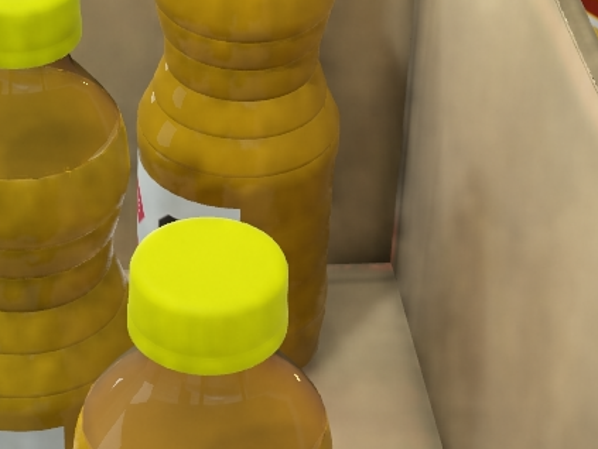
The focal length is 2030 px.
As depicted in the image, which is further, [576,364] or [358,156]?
[358,156]

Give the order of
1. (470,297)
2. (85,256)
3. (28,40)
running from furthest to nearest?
(470,297), (85,256), (28,40)

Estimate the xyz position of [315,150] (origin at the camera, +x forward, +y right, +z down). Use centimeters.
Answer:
(60.8, 0.5, -2.2)

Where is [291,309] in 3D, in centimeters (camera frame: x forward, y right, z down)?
(64.1, -0.2, 2.7)

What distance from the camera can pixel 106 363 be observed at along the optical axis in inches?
20.77

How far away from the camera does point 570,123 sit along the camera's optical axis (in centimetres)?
49.1

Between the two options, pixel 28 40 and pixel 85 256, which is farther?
pixel 85 256

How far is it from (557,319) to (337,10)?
180 millimetres

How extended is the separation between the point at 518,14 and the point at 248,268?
0.172m

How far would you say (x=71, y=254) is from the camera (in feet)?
1.655

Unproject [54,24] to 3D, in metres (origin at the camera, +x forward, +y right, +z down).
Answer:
(0.475, -0.057, -0.047)

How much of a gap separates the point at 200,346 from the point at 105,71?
11.07 inches

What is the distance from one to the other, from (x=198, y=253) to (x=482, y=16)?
0.203 metres

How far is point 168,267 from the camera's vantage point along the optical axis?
396 millimetres

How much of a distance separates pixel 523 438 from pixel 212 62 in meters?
0.141

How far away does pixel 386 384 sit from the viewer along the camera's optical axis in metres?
0.665

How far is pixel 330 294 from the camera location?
70.1 cm

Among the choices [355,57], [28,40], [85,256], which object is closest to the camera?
[28,40]

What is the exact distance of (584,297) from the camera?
0.484 metres

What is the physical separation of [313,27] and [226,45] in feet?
0.088

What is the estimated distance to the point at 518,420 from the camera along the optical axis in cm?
54.9

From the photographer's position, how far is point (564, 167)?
49.7cm

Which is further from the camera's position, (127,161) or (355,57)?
(355,57)
